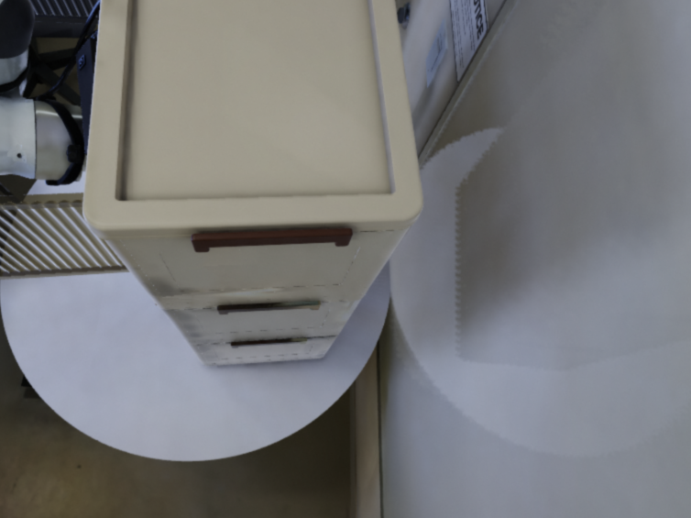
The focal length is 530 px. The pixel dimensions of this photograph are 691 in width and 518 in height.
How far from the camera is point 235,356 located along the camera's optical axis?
110.1 centimetres

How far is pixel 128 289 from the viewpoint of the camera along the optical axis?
1.224 meters

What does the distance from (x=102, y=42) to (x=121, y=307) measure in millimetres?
841

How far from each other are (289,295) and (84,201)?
303 millimetres

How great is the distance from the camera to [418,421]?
1.037m

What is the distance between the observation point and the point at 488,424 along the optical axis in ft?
2.357

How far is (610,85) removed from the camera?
1.594 ft

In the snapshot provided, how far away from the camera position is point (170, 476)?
1.758 m

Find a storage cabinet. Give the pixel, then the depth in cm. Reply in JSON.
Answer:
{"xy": [231, 324], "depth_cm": 81.7}

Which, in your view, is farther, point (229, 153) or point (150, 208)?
point (229, 153)

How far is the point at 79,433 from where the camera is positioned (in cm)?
175.8

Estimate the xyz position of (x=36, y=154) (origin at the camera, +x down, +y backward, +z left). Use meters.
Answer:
(-0.113, -0.568, 0.334)

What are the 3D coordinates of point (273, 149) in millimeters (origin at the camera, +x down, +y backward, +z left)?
(-100, -482, 66)

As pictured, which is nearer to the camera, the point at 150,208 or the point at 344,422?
the point at 150,208

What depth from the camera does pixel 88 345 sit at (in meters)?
1.170

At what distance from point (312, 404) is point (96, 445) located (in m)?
0.979

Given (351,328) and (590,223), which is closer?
(590,223)

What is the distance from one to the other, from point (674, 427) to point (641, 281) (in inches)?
4.55
